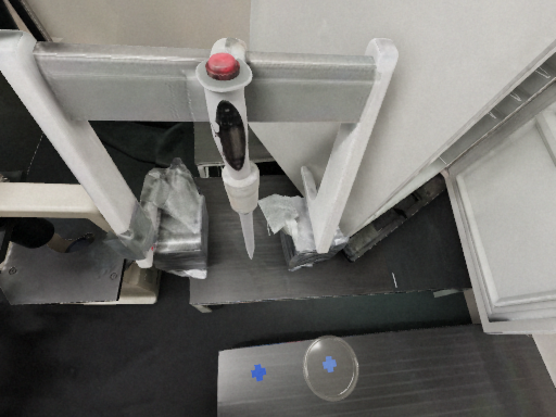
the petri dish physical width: 9.3cm
